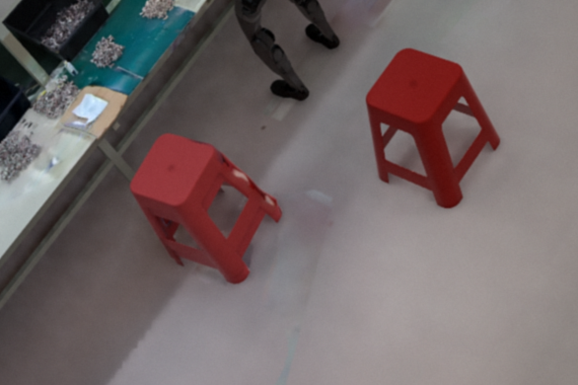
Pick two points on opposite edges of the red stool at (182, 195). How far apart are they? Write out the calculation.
Physical size: about 50.4 cm
Edges: (138, 169), (245, 233)
Apparent size = sqrt((245 - 138)^2 + (233 - 169)^2) = 125 px
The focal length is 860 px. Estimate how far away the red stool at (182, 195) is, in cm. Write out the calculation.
Distance = focal length * physical size / apparent size = 860 * 50.4 / 125 = 346.8 cm
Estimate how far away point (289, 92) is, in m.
3.883
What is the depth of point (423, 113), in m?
3.031
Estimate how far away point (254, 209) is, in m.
3.502
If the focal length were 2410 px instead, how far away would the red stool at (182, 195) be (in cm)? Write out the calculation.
Distance = focal length * physical size / apparent size = 2410 * 50.4 / 125 = 971.7 cm
